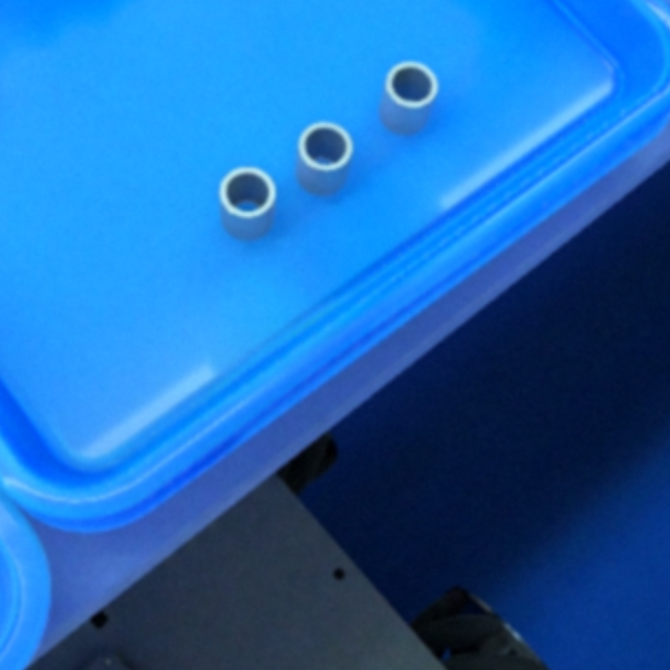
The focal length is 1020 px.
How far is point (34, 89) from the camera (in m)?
0.492
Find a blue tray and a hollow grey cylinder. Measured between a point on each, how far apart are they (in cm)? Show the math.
Blue tray: at (1, 576), depth ≈ 42.2 cm
Hollow grey cylinder: at (256, 188), depth ≈ 46.8 cm
Gap across the image ≈ 19.3 cm
Depth gap = 46.8 − 42.2 = 4.6 cm
Total distance = √(gap across the image² + depth gap²) = √(19.3² + 4.6²) = 19.8 cm
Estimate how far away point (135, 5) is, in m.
0.513
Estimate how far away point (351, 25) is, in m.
0.523
